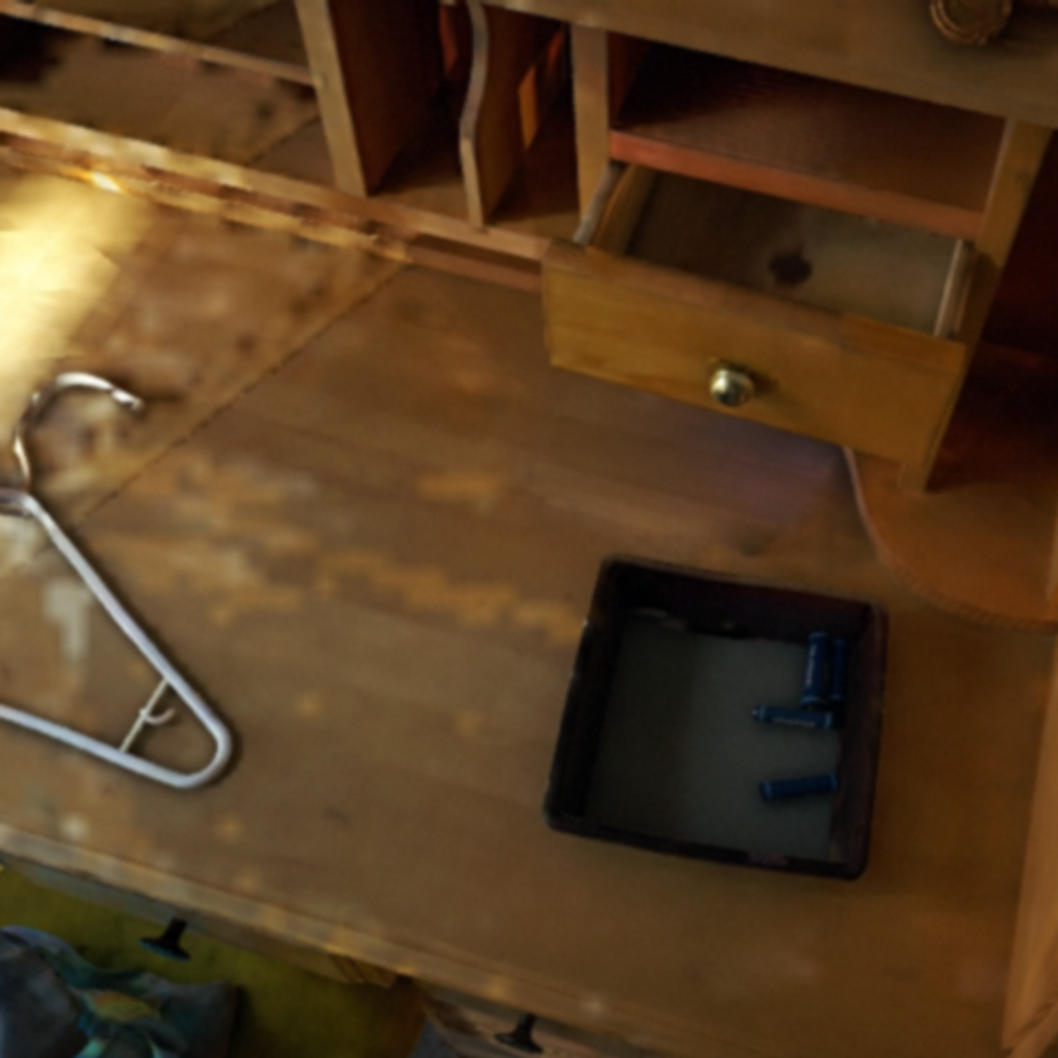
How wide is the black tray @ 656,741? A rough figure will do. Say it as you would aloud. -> seventeen centimetres
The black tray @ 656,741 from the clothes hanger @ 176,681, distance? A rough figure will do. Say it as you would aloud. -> twenty-eight centimetres
